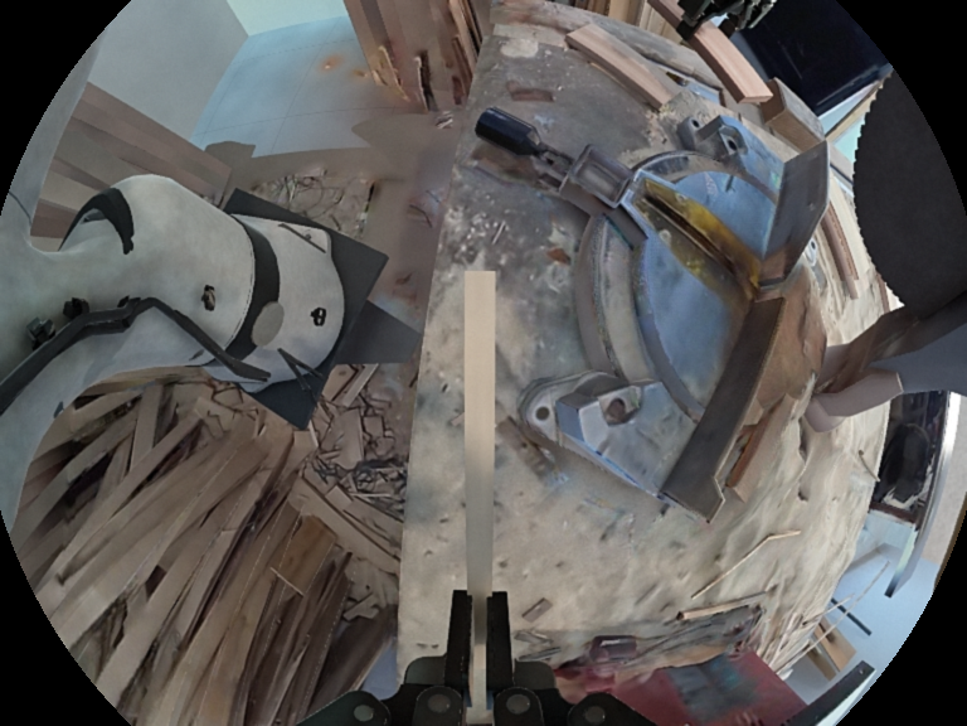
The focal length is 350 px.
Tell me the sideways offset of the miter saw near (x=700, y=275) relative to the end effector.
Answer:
Roughly 200 millimetres to the right.
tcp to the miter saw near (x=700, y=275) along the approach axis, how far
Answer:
Approx. 202 millimetres.
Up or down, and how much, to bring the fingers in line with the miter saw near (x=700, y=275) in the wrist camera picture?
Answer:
Looks like 122 millimetres up.
